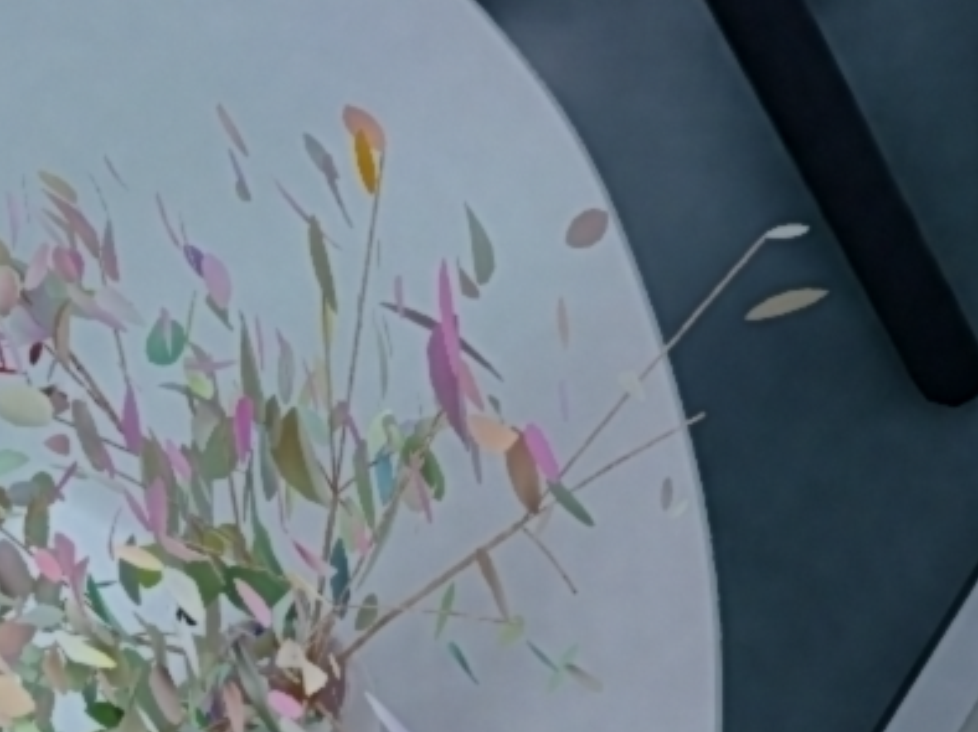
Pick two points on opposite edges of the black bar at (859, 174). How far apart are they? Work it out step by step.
Real size ≈ 4.1 cm
Edge pixels: (812, 200), (885, 161)
Size in pixels = √((885 − 812)² + (200 − 161)²) = 83 px
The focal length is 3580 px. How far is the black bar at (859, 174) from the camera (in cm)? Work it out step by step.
Distance = focal length × real size ÷ size in pixels = 3580 × 4.1 ÷ 83 = 176.8 cm
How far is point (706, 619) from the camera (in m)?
1.12
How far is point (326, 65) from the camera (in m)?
1.18
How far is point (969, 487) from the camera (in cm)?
192.9
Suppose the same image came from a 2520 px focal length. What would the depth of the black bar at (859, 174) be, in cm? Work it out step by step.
Distance = focal length × real size ÷ size in pixels = 2520 × 4.1 ÷ 83 = 124.5 cm
